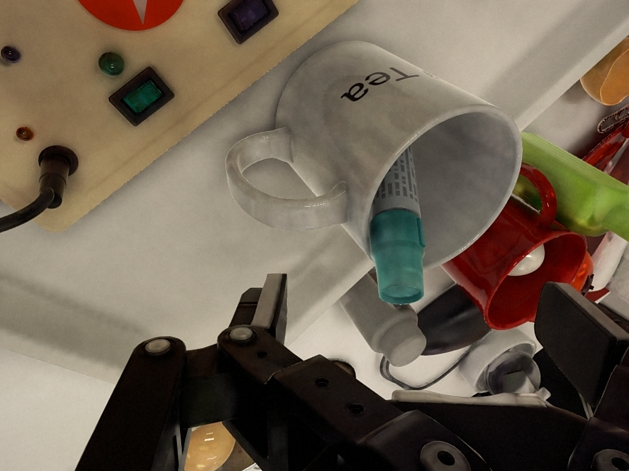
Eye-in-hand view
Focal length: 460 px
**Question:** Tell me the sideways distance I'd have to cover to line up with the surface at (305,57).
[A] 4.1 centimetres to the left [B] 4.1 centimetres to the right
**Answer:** [A]

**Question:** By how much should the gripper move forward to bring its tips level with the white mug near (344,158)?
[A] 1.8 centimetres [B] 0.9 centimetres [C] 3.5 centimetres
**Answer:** [C]

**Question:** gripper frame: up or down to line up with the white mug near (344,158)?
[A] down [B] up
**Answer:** [B]

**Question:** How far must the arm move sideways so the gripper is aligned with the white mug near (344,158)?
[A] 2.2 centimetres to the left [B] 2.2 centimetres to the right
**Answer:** [A]

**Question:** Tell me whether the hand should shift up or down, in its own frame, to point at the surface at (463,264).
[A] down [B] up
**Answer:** [A]

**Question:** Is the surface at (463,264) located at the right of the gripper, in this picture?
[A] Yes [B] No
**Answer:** [A]

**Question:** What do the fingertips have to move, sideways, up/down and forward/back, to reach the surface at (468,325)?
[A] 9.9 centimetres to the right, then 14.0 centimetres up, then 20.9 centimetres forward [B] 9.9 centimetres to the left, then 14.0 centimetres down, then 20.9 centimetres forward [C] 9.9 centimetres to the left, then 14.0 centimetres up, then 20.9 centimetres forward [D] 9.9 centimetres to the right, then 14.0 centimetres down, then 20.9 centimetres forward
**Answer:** [D]

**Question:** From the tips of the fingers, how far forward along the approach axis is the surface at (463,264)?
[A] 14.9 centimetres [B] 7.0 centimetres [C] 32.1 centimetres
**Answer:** [A]

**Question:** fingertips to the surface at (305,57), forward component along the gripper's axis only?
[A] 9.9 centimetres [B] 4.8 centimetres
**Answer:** [A]

